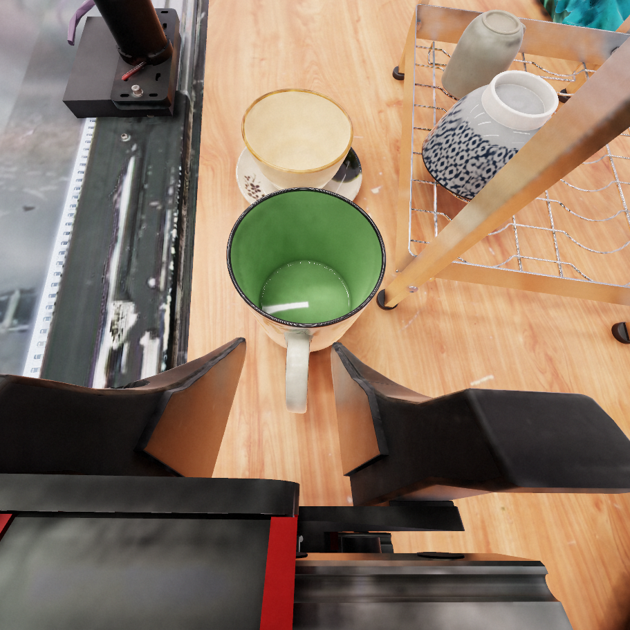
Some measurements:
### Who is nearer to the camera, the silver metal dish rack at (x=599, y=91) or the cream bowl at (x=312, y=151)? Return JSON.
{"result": "silver metal dish rack"}

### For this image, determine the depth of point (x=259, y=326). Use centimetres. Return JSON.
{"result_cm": 24.6}

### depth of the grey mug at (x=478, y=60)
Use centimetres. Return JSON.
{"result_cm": 24.6}

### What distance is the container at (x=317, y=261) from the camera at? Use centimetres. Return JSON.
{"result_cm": 25.7}

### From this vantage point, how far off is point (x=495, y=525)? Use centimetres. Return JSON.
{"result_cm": 20.8}

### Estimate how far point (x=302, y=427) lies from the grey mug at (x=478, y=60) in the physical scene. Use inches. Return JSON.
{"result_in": 16.5}

